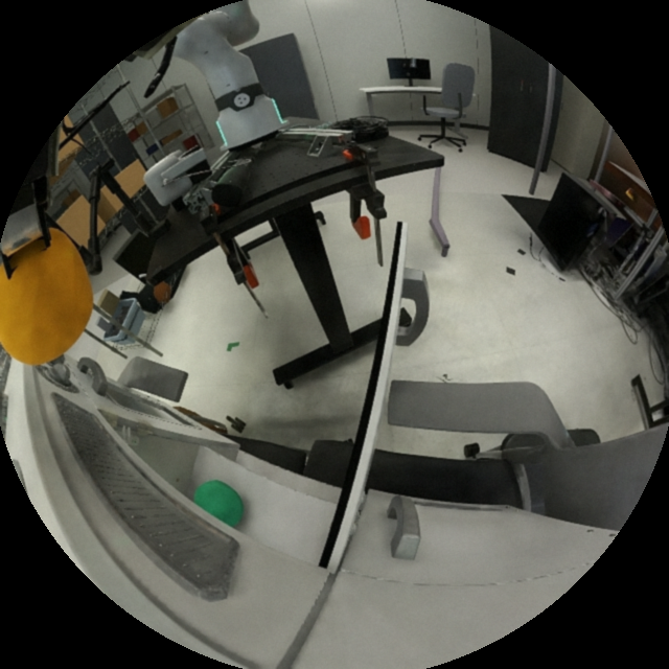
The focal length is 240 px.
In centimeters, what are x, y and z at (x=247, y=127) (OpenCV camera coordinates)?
(-19.8, -47.0, 37.1)

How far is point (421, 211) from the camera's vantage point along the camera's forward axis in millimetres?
1418

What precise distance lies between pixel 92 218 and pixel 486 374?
1.26 meters

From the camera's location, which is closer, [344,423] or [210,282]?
[344,423]

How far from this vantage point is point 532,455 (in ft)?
0.78

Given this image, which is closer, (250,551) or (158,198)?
(250,551)

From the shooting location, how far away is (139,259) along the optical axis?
1.32 m

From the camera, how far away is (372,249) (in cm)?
130.4

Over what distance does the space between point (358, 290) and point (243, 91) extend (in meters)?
0.98

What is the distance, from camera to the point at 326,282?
60.8cm

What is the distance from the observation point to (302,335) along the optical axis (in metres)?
1.11

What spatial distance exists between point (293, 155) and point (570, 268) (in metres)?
1.66

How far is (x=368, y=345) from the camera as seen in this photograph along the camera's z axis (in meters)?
1.02

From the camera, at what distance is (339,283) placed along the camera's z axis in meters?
1.22

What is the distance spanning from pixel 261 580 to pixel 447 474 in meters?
0.41

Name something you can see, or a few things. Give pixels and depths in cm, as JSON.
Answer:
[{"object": "black cylinder", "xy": [222, 195], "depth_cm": 30.5}, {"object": "cabinet door", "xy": [379, 543], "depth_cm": 11.5}]

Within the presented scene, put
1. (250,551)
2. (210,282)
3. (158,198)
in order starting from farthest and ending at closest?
(210,282), (158,198), (250,551)

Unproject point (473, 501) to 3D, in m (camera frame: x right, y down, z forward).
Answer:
(0.256, 0.308, 0.313)
